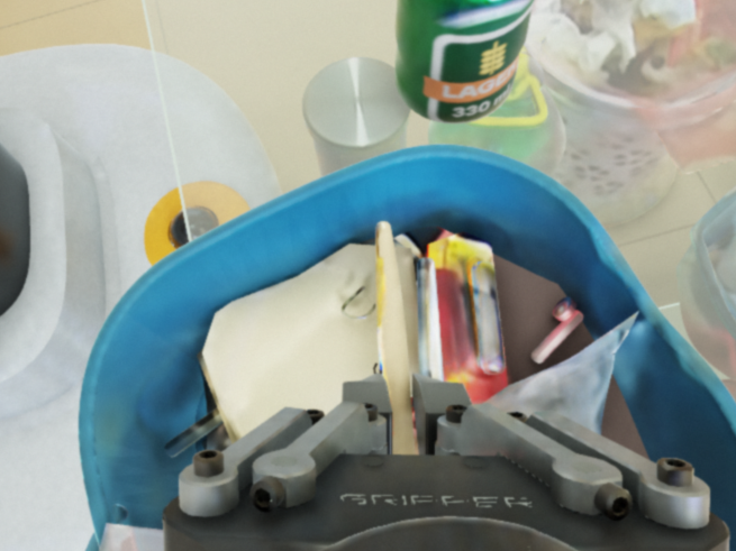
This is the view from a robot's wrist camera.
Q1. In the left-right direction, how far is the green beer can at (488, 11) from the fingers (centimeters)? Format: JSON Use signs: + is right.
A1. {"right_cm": 4.4}

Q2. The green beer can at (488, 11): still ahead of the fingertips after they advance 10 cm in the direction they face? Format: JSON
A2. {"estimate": false}

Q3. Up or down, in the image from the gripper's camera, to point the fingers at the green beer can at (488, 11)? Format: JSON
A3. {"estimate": "up"}

